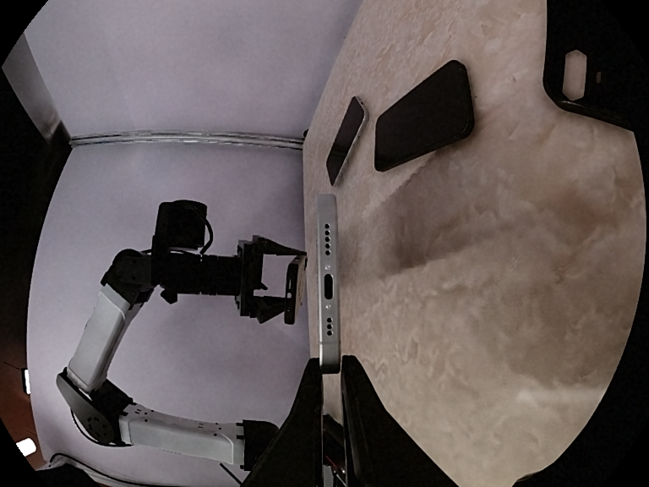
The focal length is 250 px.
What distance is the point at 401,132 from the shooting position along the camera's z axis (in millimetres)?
224

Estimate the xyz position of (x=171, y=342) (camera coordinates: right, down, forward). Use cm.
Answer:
(-36.4, 23.6, 49.5)

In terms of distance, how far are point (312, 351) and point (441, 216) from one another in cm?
44.6

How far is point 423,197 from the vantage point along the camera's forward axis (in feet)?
0.687

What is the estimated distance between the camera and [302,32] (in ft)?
1.380

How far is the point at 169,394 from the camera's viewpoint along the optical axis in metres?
0.448

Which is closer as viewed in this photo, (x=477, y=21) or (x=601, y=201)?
(x=601, y=201)

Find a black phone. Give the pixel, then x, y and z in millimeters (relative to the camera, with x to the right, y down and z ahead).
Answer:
(420, 115), at (85, -113, 194)

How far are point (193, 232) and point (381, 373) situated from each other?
0.292 metres

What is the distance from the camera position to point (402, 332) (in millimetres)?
227

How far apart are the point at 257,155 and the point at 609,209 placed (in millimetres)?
802

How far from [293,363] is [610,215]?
62.9cm

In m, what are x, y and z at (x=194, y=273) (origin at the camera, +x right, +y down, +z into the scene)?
(-0.168, 0.039, 0.298)

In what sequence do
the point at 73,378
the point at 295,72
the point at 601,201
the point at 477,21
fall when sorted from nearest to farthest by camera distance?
the point at 601,201 < the point at 477,21 < the point at 73,378 < the point at 295,72

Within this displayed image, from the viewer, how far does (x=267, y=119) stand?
67.7 cm

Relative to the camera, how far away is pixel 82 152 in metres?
0.545

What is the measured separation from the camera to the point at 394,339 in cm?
24.0

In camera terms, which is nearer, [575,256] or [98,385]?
[575,256]
